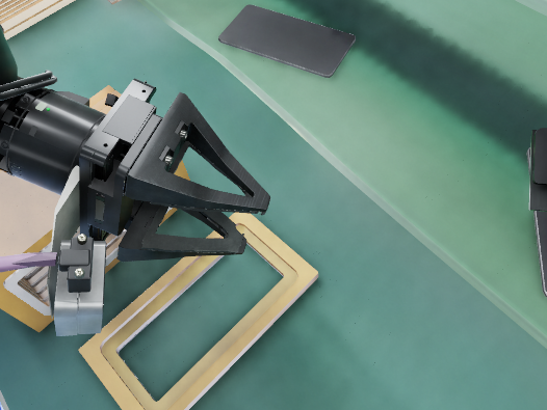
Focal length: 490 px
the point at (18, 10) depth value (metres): 0.70
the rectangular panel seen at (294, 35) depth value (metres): 0.65
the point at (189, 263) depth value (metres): 0.48
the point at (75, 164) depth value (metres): 0.28
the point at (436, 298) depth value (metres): 0.46
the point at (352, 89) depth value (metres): 0.60
